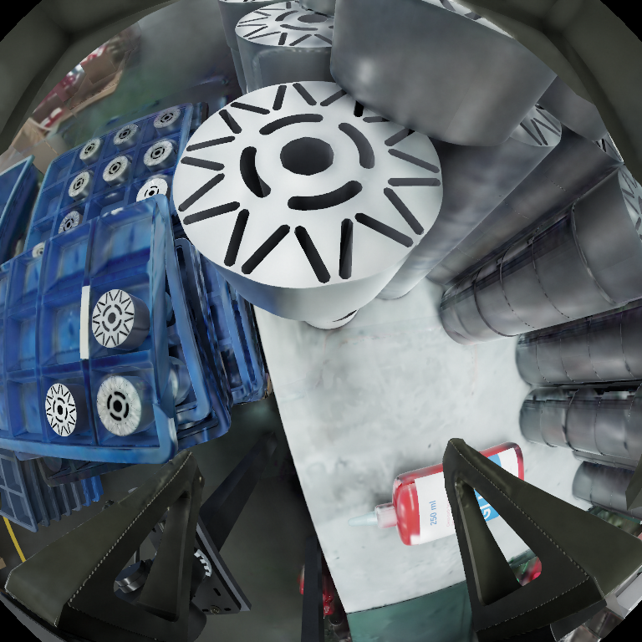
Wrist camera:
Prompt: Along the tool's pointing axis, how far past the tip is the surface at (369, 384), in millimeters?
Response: 182 mm

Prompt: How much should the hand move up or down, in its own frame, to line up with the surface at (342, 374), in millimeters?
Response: 95 mm down

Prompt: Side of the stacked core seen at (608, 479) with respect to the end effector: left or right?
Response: right

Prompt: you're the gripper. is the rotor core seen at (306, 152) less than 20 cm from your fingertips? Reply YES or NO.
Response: YES

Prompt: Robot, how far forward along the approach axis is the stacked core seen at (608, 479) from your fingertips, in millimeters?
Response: 27 mm

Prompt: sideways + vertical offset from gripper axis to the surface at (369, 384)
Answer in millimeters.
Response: 59 mm right, 105 mm down

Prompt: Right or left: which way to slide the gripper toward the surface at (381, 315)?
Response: right

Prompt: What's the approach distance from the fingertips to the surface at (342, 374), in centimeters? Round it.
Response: 19 cm

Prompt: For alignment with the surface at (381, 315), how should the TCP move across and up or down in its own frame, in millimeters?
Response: 75 mm right, 42 mm down

